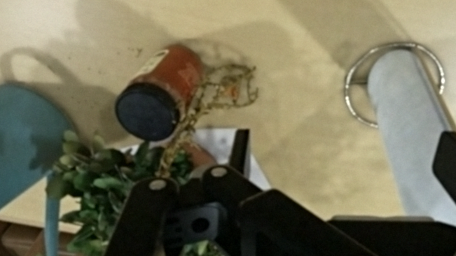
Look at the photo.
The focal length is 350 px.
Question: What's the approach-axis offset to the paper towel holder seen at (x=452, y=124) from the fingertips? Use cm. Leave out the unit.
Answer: 13.3

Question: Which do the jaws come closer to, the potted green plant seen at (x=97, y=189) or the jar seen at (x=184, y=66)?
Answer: jar

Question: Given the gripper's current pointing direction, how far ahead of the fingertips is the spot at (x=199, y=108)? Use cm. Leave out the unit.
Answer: 28.7

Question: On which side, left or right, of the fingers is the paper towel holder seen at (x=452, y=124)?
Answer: right

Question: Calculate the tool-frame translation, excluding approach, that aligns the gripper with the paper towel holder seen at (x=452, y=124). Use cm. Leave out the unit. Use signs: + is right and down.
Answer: 12.7, 5.3

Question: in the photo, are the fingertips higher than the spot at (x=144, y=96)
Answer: no

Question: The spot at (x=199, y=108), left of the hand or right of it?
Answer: left

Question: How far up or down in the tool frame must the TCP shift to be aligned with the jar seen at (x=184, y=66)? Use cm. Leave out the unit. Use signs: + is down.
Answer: 4.6

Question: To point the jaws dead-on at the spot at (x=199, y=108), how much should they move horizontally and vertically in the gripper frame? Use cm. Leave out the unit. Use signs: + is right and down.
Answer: -13.1, 9.8

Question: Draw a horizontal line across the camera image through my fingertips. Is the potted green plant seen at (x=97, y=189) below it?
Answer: yes

